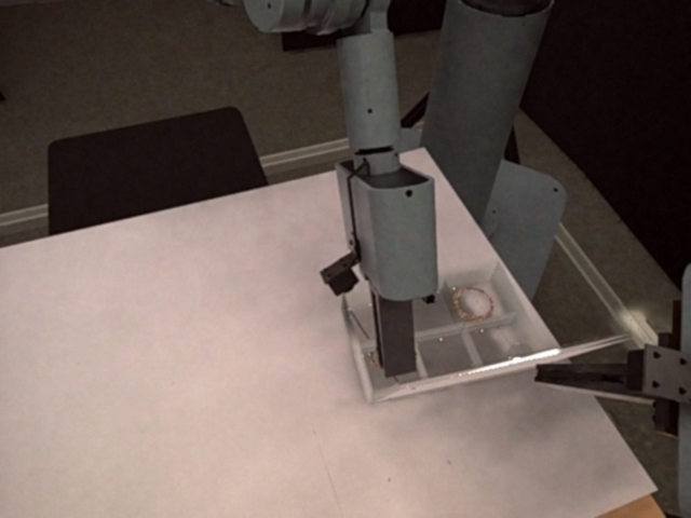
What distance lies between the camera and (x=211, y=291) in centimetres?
58.6

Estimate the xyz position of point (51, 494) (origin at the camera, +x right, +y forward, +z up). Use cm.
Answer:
(-26.2, 45.1, -21.0)

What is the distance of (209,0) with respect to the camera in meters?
0.43

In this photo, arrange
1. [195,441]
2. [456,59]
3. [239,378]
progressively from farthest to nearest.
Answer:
[456,59]
[239,378]
[195,441]

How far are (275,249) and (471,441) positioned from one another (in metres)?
0.31

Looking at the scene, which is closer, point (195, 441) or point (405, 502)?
point (405, 502)

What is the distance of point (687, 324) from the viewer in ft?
0.98

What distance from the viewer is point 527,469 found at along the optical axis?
471mm

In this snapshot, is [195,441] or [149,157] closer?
[195,441]

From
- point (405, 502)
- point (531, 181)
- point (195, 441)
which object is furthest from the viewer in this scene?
point (531, 181)

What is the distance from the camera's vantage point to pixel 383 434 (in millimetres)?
489

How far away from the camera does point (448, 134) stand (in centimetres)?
93.3

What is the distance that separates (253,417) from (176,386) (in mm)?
87

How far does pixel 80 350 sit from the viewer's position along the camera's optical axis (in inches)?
21.16

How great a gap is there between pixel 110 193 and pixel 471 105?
0.67m

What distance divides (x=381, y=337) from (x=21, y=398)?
0.37 meters

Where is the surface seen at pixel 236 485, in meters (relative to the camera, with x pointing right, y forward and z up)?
(-0.098, 0.459, -0.205)

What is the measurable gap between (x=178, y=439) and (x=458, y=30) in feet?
2.31

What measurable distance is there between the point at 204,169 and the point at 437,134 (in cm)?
44.9

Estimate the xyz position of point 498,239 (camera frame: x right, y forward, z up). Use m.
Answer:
(0.345, 1.145, 0.045)

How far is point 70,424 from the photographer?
489 millimetres

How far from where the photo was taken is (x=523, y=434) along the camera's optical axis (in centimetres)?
49.1

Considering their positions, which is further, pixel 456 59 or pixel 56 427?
pixel 456 59
